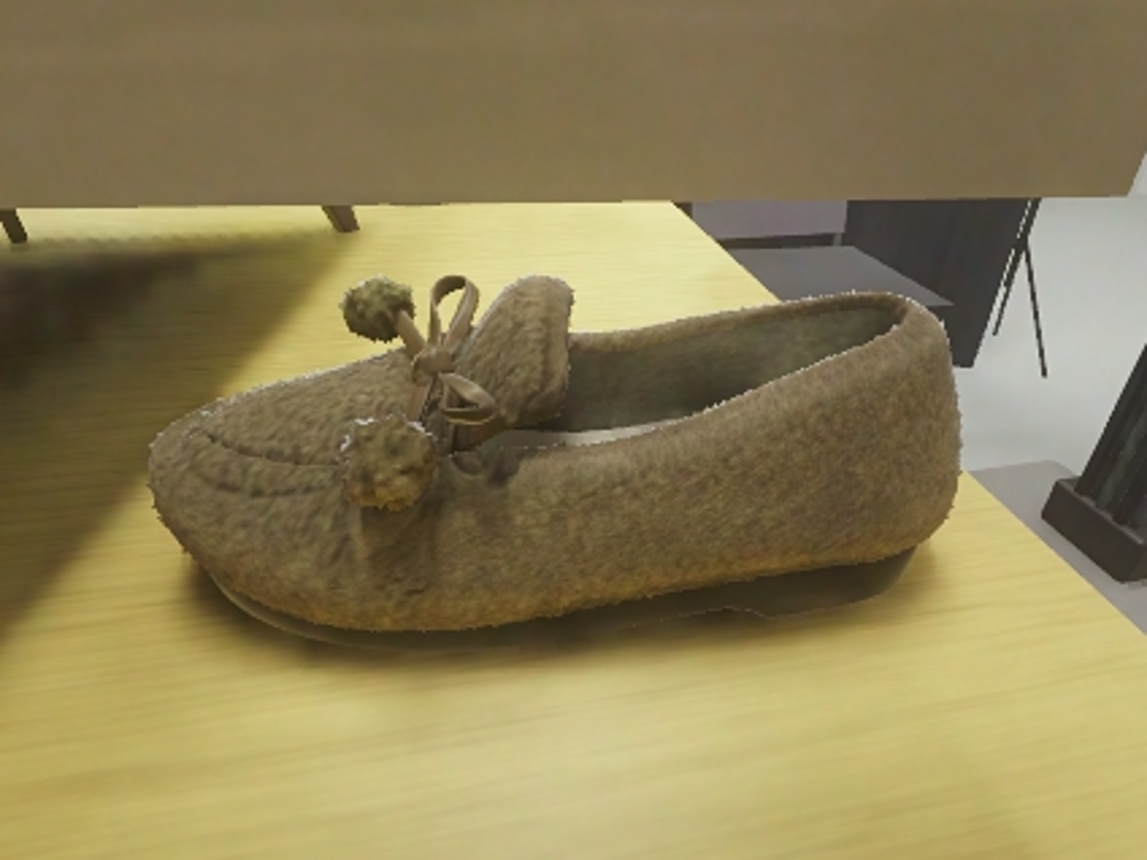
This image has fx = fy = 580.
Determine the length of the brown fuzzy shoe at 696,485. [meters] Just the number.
0.227
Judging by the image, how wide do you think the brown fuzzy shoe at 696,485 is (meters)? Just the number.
0.103
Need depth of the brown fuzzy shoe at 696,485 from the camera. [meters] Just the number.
0.147
